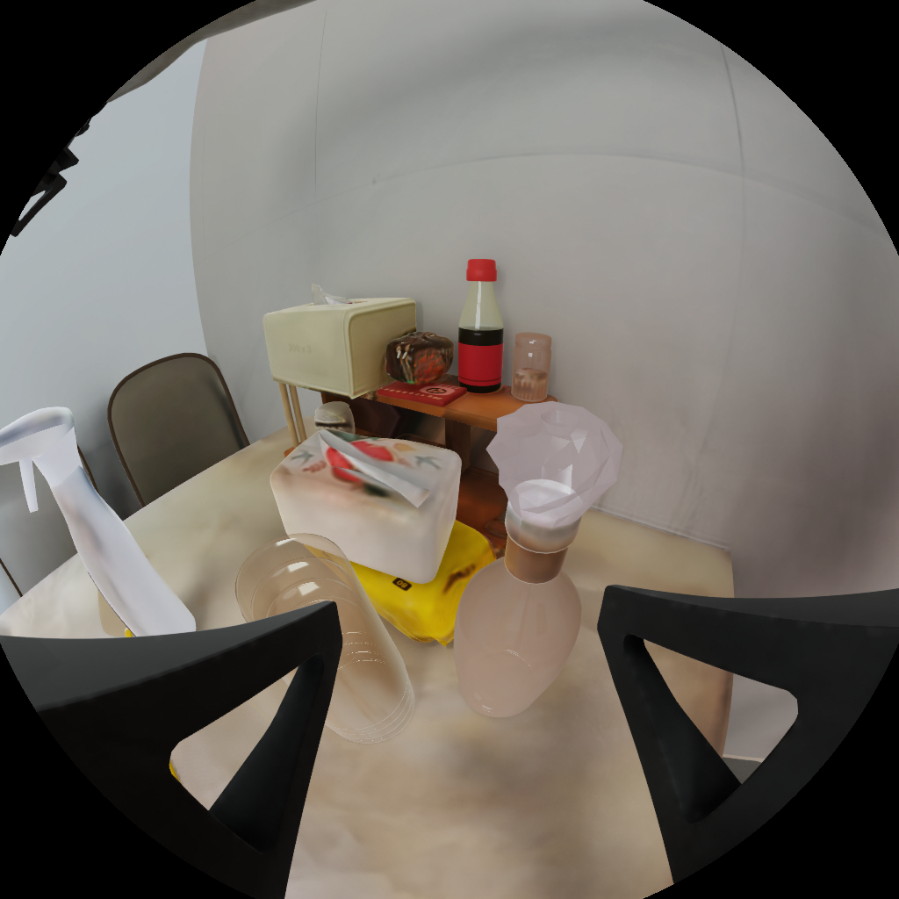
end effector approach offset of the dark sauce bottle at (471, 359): 29.7cm
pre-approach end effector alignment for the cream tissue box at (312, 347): 16.9cm to the left / 12.9cm up
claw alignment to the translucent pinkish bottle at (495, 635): 1.6cm to the right / 5.3cm down
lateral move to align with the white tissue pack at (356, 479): 7.3cm to the left
